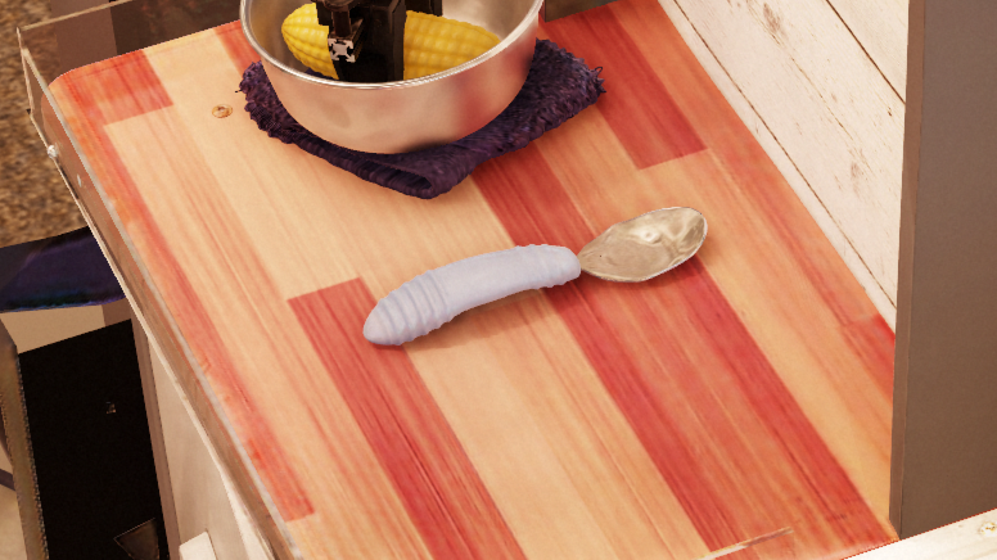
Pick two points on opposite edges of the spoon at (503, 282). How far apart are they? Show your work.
True size ≈ 13.3 cm
Endpoints: (366, 319), (706, 229)
Size in the image = √((706 − 366)² + (319 − 229)²) = 352 px
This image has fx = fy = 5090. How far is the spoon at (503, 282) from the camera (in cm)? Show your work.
Depth = focal length × true size / size in the image = 5090 × 13.3 / 352 = 192.3 cm
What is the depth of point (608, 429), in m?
1.830
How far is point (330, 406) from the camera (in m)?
1.855
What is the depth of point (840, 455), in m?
1.808
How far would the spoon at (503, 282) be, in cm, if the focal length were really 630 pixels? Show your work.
Depth = focal length × true size / size in the image = 630 × 13.3 / 352 = 23.8 cm
